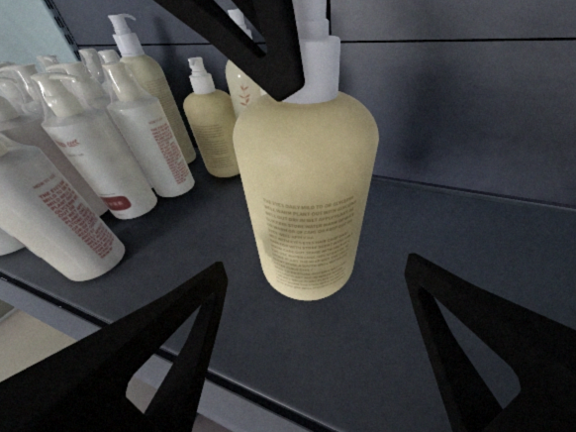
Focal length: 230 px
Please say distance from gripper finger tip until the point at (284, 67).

It's 84 mm.

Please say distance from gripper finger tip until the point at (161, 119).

It's 322 mm.

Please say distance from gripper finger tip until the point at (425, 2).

It's 313 mm.

